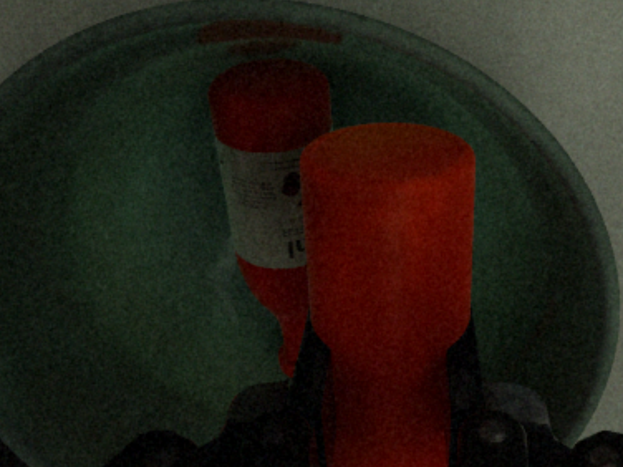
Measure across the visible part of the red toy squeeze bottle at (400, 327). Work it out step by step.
True size: about 3.3 cm
Endpoints: (313, 327), (467, 327)
Apparent size = 467 - 313 = 154 px
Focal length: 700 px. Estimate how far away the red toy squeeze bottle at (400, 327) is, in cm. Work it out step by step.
Distance = focal length * true size / apparent size = 700 * 3.3 / 154 = 15.0 cm
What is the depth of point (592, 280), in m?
0.168
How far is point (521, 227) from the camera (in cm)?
20.3
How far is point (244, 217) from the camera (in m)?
0.196
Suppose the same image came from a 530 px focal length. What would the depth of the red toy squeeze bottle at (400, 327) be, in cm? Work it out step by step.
Distance = focal length * true size / apparent size = 530 * 3.3 / 154 = 11.4 cm
